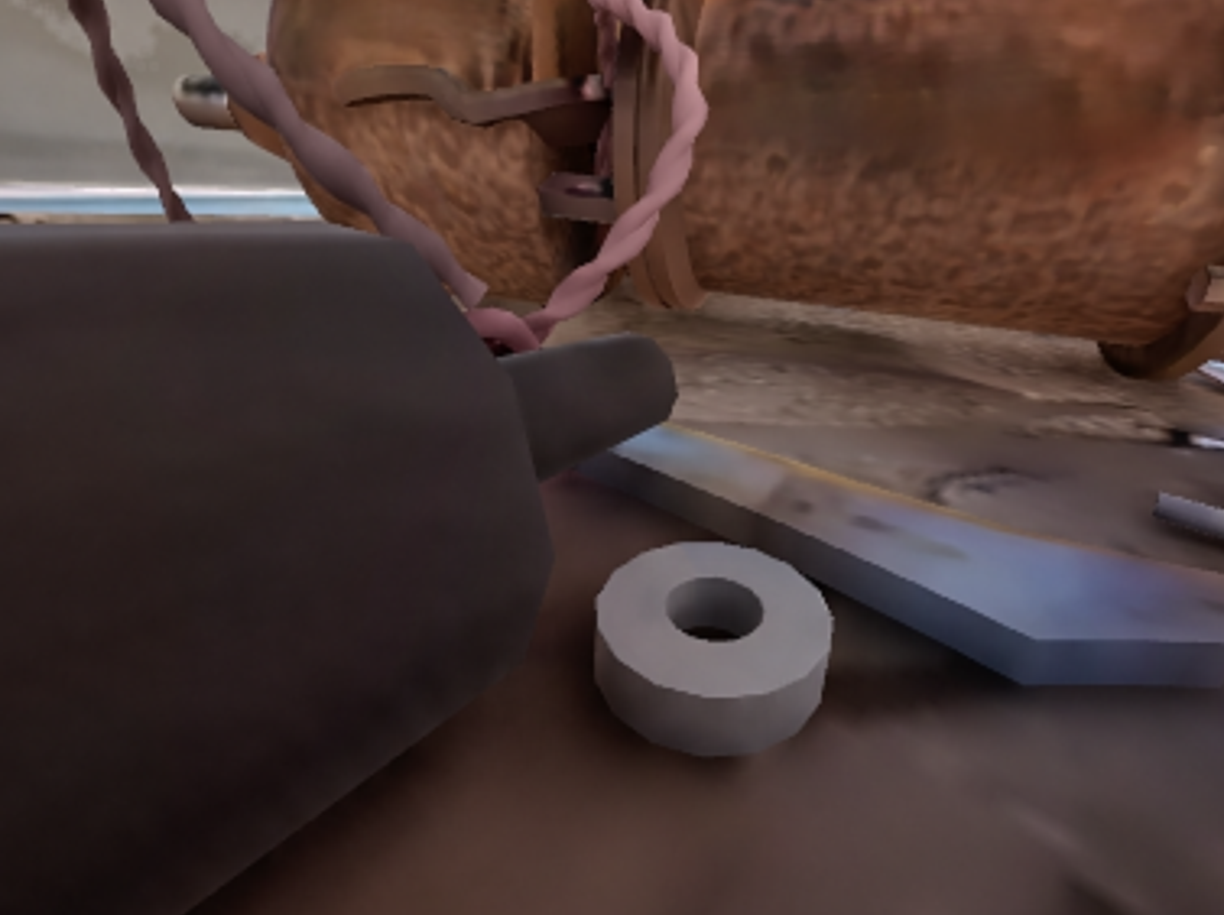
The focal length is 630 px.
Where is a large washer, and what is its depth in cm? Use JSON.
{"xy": [751, 605], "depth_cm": 9.4}
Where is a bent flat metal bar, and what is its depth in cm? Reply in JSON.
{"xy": [1147, 621], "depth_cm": 9.6}
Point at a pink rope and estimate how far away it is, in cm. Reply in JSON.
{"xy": [326, 163], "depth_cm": 9.9}
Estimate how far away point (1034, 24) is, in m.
0.195
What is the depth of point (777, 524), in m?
0.115
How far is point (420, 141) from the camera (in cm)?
23.0
